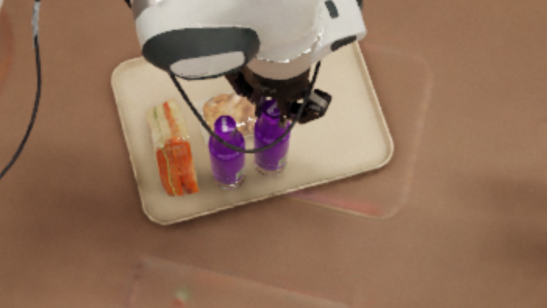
depth reading for the sandwich located at (x=178, y=143) - 1.1 m
depth margin the spot at pixel (x=216, y=196) over the spot at pixel (x=136, y=7) - 0.4 m
measured distance the spot at pixel (x=249, y=163) to the spot at pixel (x=504, y=141) - 0.4 m
the spot at pixel (x=71, y=152) distance to camera - 1.2 m
Distance (the sandwich located at (x=178, y=143), the spot at pixel (x=58, y=35)) - 0.3 m
the spot at pixel (x=216, y=196) to the spot at pixel (x=10, y=193) straight line - 0.3 m
the spot at pixel (x=249, y=163) depth value - 1.2 m
the spot at pixel (x=58, y=35) camera range - 1.3 m
